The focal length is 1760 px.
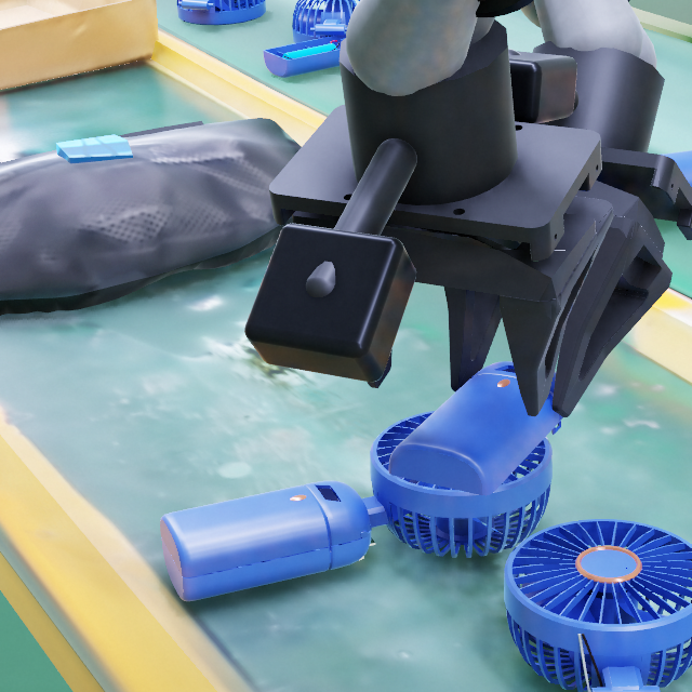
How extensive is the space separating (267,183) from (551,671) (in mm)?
535

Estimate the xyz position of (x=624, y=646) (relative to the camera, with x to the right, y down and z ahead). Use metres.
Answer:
(0.109, 0.117, 0.689)

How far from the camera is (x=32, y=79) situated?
61.98 inches

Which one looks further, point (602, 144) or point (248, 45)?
point (248, 45)

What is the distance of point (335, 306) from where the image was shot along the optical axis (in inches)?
21.02

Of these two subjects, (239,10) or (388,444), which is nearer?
(388,444)

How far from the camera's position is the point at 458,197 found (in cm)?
58.7

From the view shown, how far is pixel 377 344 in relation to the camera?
1.750 feet

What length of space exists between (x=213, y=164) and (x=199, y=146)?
23 millimetres

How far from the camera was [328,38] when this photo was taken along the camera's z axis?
1539mm

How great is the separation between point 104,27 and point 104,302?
527 millimetres

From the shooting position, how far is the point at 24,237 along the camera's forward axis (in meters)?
1.113

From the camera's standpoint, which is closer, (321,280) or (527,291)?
(321,280)

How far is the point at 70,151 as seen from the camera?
1.172m

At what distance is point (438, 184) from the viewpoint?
583mm

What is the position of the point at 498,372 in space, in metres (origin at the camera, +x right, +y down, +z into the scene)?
(0.062, 0.011, 0.712)

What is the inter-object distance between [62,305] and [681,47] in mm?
678
